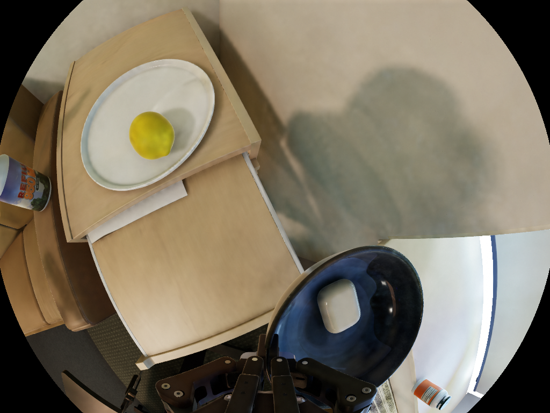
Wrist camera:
depth of the open wooden drawer near <201, 258>
Give it in mm. Number only.
282
Homework: given the wrist camera view, must the robot's hand move up or down to point directly at the open wooden drawer near <201, 258>?
up
how much do we shift the wrist sideways to center the fingers on the open wooden drawer near <201, 258>
Give it in mm.
left 110
How far should you strafe to line up with the yellow lemon? Give it in mm.
left 140
How far apart sideways are the gripper tips and the white earbud case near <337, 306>, and in what direction? Give it in mm.
right 68
Determine, in the wrist camera frame, whether the TCP must shift up or down to point straight at the white earbud case.
up
What's the camera's distance to the white earbud case? Give it in mm. Number only.
172
